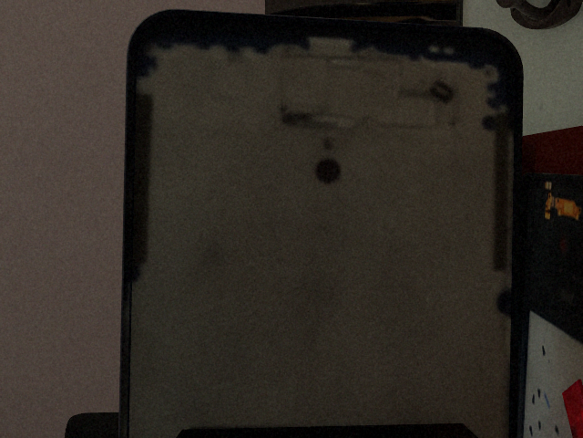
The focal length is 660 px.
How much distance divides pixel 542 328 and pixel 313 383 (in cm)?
18.2

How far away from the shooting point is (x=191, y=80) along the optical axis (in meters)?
0.12

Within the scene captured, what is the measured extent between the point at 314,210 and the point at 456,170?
29 millimetres

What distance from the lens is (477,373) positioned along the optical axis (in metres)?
0.13

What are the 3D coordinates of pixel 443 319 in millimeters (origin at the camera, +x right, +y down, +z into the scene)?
(30, 20, 128)

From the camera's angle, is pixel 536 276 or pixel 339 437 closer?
pixel 339 437

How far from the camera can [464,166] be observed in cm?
12.9

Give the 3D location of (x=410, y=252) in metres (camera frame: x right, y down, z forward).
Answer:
(0.023, 0.006, 0.127)

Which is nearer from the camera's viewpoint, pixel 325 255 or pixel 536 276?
pixel 325 255

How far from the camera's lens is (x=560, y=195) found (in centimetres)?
25.9

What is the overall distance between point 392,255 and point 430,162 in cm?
2.0

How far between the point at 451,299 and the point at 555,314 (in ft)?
0.51

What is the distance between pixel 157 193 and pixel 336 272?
37mm

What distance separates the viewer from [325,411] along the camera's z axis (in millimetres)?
125

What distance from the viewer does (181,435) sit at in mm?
121

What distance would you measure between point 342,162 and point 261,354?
1.54 inches

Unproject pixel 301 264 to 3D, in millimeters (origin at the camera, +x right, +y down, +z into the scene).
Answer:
(2, 9, 125)

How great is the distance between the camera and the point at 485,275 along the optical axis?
129 mm

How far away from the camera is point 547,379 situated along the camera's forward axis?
0.27 meters

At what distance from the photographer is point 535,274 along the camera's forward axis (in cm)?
28.3

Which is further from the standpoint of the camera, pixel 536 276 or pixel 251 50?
pixel 536 276
